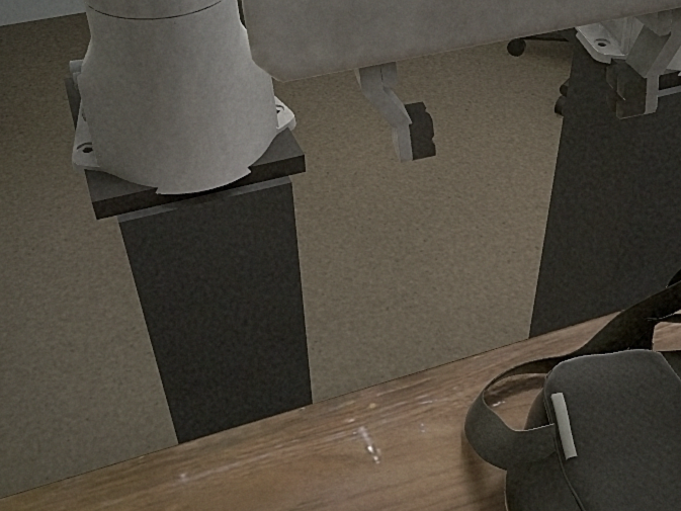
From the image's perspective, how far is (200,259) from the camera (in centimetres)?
71.5

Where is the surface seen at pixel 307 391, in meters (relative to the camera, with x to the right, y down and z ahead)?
(-0.034, 0.140, 0.872)

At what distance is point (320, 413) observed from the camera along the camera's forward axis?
51.5cm

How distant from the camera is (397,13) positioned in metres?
0.284

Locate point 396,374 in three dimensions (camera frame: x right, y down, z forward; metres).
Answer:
(0.111, 0.236, 1.661)

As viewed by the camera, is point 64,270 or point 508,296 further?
point 64,270

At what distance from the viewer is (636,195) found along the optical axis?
86.0 centimetres

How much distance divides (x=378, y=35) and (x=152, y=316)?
1.635ft

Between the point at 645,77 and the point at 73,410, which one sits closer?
the point at 645,77

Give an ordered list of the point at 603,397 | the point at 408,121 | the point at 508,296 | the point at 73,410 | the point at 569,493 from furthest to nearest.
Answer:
the point at 508,296, the point at 73,410, the point at 603,397, the point at 569,493, the point at 408,121

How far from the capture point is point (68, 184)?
2178 millimetres

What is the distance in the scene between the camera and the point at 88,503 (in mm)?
476

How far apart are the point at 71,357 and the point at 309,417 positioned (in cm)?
133.1

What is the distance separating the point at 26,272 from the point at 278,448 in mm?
1582

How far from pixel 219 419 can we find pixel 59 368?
96.7 cm

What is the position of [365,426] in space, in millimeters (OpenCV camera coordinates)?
(15, 103, 506)

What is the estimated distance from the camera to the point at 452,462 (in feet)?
1.587

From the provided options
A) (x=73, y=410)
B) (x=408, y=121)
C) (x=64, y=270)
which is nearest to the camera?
(x=408, y=121)

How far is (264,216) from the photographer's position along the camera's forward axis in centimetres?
70.9

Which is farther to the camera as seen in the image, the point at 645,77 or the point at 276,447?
the point at 276,447

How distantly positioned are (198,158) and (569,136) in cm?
47.3

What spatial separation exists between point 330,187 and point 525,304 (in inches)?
24.01

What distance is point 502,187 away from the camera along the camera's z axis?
2105mm
